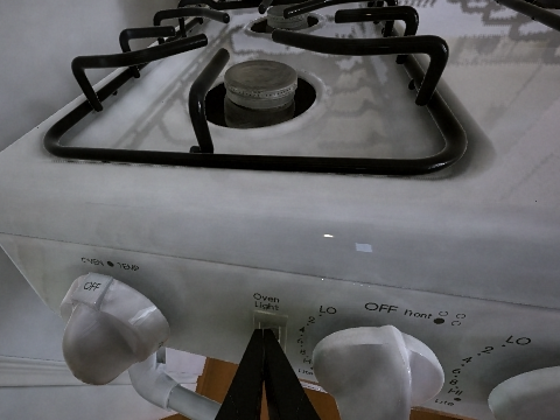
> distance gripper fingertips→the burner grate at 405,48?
The gap is 15.2 centimetres.
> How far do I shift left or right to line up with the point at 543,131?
About 11.8 centimetres to the right.
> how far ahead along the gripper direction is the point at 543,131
Close to 1.4 centimetres.
